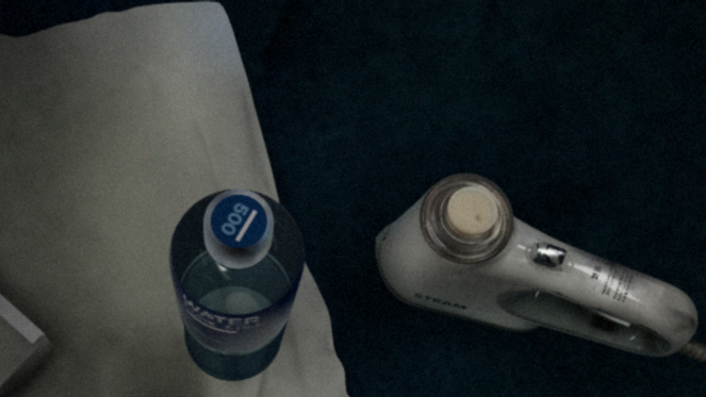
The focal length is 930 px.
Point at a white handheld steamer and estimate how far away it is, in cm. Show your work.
Pixel: (505, 276)
Edges: (386, 225), (694, 303)
Apparent size = sqrt((694 - 386)^2 + (303 - 225)^2) = 318 px
Physical size ≈ 19.6 cm
Depth = focal length * physical size / apparent size = 930 * 19.6 / 318 = 57.3 cm
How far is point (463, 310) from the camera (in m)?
0.634
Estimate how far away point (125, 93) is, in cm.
67.6
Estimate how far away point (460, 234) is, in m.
0.556
